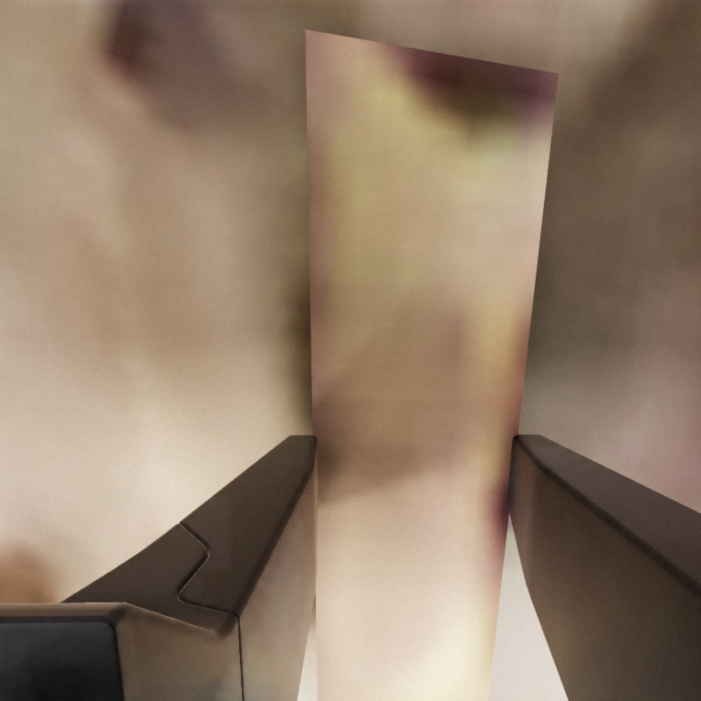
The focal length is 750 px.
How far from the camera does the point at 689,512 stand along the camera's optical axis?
0.253 feet

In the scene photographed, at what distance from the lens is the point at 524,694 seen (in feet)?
0.563

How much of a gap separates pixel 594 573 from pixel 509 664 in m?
0.102

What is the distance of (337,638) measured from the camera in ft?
0.385

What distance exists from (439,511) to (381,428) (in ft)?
0.053

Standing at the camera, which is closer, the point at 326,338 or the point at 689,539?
the point at 689,539

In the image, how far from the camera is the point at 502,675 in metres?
0.170

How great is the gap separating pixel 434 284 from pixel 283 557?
0.136 ft

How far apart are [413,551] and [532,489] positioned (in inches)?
0.99

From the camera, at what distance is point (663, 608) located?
0.066 m

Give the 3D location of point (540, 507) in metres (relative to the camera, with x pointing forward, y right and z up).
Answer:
(0.093, 0.024, -0.019)

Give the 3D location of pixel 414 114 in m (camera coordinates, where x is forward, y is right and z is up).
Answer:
(0.091, 0.008, 0.029)

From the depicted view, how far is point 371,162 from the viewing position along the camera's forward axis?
92 millimetres

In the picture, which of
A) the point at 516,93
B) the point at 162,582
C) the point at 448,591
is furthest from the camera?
the point at 448,591

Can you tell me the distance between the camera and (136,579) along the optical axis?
62mm

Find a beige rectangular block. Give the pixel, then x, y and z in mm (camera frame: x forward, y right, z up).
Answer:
(464,181), at (93, 14, 21)

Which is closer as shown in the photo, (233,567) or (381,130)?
(233,567)

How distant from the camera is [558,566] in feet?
0.289
